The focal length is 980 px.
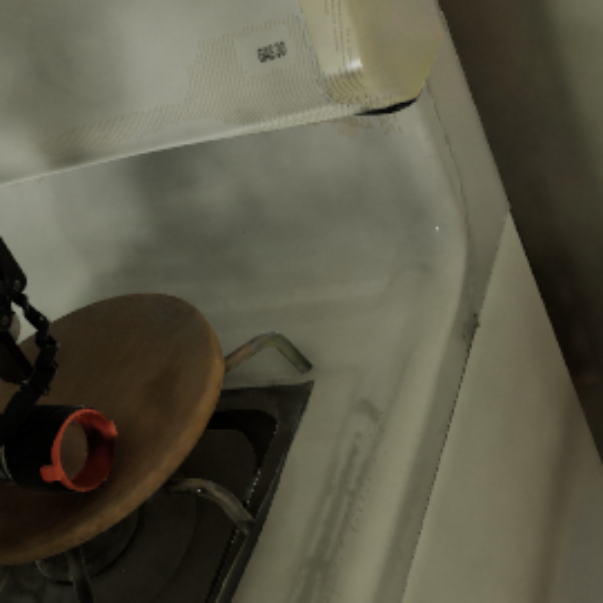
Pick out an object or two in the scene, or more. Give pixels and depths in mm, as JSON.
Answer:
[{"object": "glass spice jar", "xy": [76, 459], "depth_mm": 457}]

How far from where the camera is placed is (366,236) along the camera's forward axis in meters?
0.55

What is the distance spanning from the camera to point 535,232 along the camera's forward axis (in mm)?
801

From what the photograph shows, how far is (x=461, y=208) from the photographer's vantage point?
51.9cm

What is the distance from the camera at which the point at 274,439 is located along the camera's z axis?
0.51m

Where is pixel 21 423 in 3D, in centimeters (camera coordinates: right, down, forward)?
(-12.8, 5.7, 44.4)

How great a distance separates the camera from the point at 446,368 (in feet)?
1.58

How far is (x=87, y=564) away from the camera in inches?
19.45

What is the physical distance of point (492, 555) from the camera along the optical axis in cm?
51.8

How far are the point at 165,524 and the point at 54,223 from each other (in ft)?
0.71

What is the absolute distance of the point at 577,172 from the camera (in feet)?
2.46

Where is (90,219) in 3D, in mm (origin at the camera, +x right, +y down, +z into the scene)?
(-130, -48, 612)

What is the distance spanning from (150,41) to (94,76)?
0.04 metres
